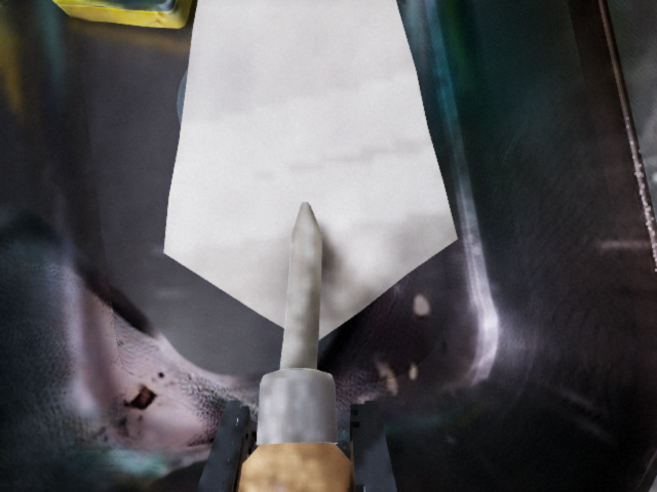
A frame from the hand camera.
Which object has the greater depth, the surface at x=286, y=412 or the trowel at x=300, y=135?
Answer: The trowel at x=300, y=135.
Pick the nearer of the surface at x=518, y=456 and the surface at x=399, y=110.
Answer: The surface at x=399, y=110.
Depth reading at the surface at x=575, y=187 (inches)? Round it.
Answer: About 8 inches.
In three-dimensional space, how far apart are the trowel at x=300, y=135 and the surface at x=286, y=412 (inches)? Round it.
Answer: About 4 inches.
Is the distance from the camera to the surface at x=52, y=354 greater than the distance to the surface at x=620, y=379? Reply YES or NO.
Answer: YES.
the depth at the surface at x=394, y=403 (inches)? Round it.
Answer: About 11 inches.
